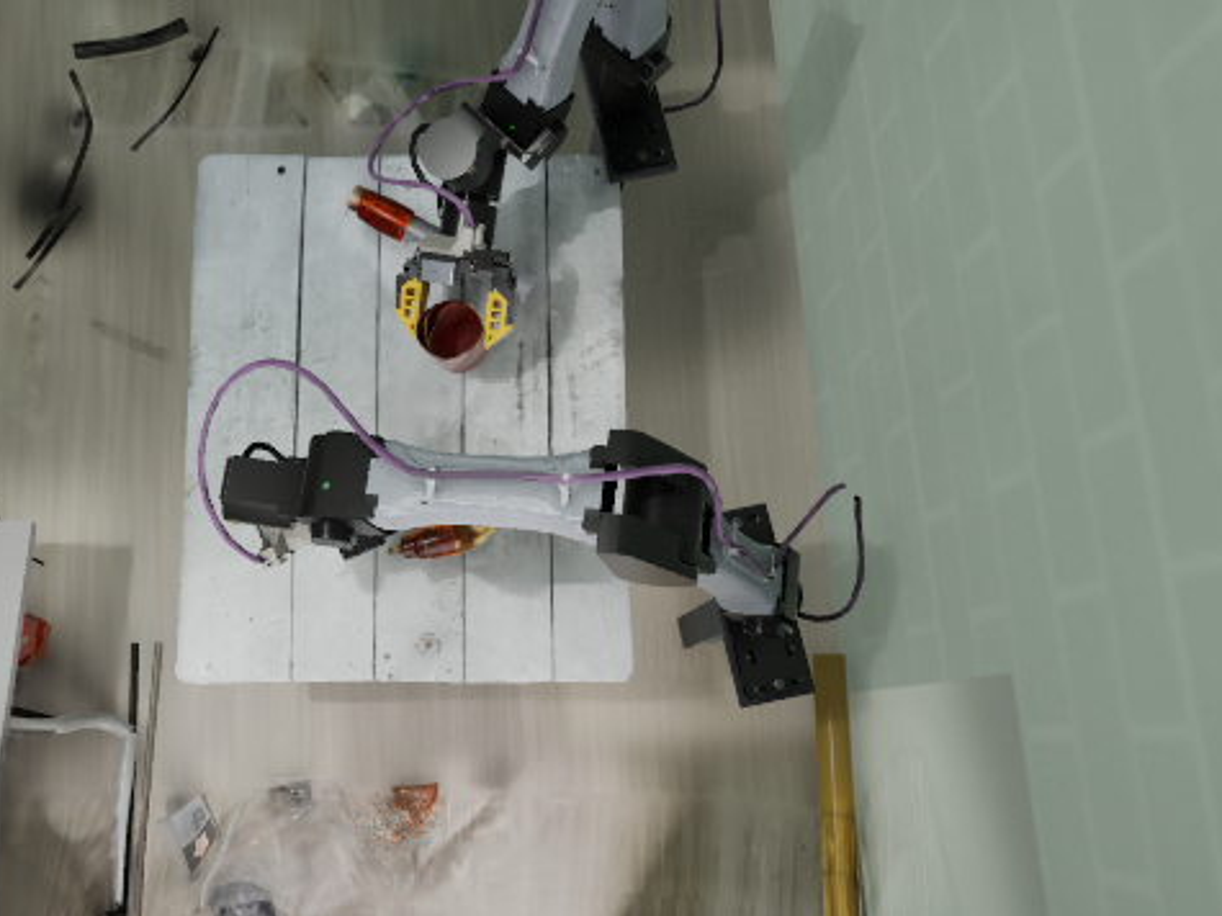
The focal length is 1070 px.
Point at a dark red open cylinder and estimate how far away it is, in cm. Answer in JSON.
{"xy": [438, 328], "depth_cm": 117.4}
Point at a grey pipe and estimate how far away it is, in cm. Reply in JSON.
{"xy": [376, 207], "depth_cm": 121.1}
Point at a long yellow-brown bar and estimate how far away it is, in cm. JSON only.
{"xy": [827, 734], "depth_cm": 139.9}
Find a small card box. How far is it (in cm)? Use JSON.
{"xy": [194, 829], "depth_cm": 138.0}
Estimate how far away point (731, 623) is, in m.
1.14
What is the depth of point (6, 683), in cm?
120.8
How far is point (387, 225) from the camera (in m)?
1.21
